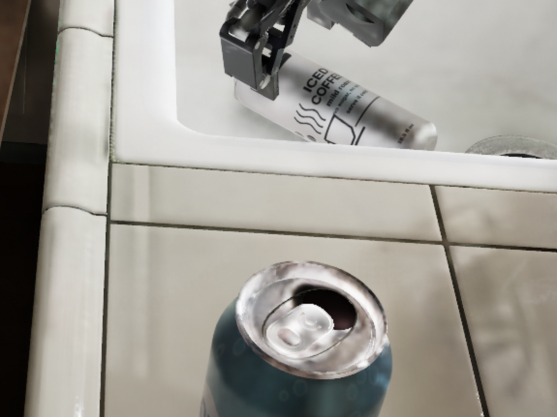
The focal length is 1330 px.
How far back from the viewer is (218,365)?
0.47 m

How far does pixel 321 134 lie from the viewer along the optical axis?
101.3 centimetres

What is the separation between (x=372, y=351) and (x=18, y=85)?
142.1cm

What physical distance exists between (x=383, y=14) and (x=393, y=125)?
0.20 m

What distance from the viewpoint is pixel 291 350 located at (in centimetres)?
46.0

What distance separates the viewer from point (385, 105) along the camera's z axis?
3.296 feet

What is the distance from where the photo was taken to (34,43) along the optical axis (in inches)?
69.90

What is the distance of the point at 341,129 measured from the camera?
100.2cm

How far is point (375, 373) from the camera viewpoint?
0.47 meters

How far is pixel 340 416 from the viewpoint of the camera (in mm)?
460

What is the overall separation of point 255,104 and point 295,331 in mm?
581

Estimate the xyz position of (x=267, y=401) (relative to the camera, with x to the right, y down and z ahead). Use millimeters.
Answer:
(-4, 66, 457)

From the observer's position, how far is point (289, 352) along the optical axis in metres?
0.46

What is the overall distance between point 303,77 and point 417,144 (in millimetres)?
102

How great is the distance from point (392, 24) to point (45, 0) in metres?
1.00

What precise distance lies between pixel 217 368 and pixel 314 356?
36 mm

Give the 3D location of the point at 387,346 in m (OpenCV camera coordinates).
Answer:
(0.039, 0.050, 0.480)

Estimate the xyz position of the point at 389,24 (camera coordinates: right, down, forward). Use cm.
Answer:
(6.8, -11.3, 81.2)
